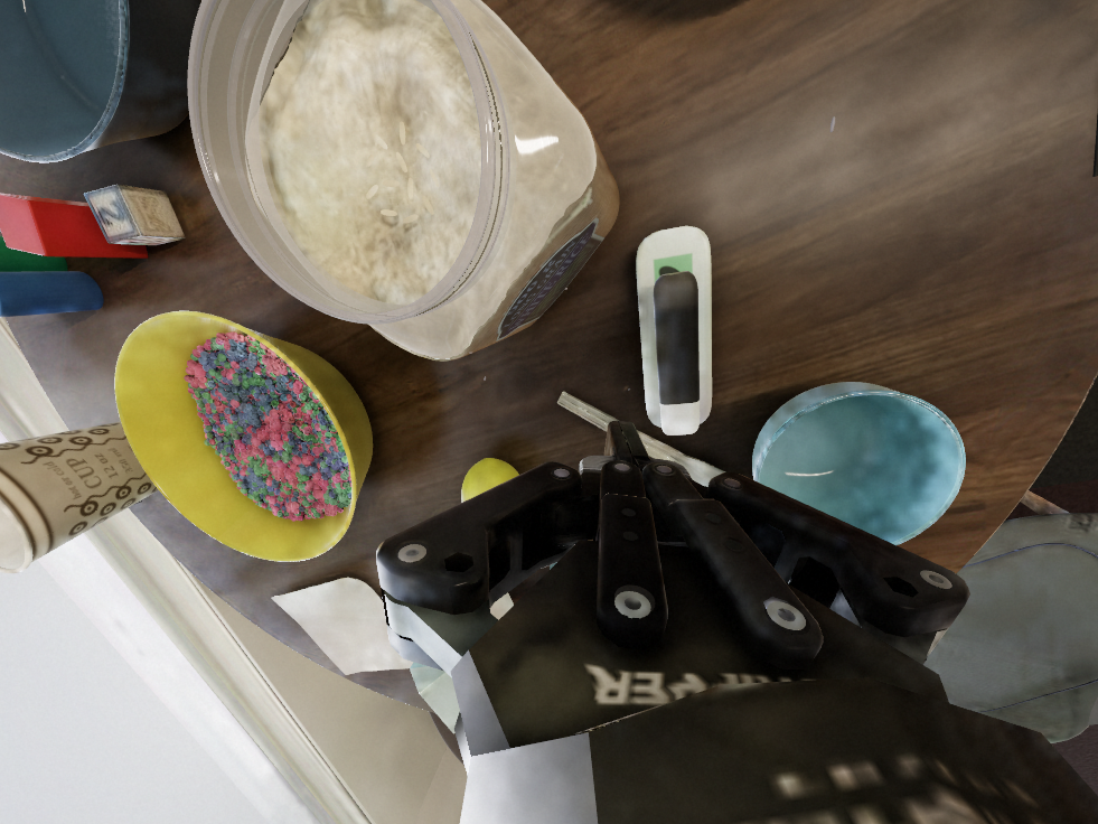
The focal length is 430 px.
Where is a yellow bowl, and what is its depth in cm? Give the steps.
Position in the image: (171, 421)
Endpoints: (115, 392), (362, 482)
Apparent size = √((362 − 115)² + (482 − 392)²) = 263 px
Physical size ≈ 18.0 cm
Depth = focal length × physical size ÷ apparent size = 430 × 18.0 ÷ 263 = 29.4 cm
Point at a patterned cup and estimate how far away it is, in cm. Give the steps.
Position in the image: (55, 497)
Endpoints: (23, 439), (42, 556)
Apparent size = √((42 − 23)² + (556 − 439)²) = 119 px
Physical size ≈ 8.2 cm
Depth = focal length × physical size ÷ apparent size = 430 × 8.2 ÷ 119 = 29.6 cm
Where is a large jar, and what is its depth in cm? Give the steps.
Position in the image: (570, 178)
Endpoints: (271, 278), (488, 6)
Apparent size = √((488 − 271)² + (278 − 6)²) = 348 px
Physical size ≈ 9.8 cm
Depth = focal length × physical size ÷ apparent size = 430 × 9.8 ÷ 348 = 12.1 cm
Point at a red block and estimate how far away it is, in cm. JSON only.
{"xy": [27, 219], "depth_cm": 25.0}
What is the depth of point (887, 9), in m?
0.18
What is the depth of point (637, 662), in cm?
6.9
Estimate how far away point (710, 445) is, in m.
0.28
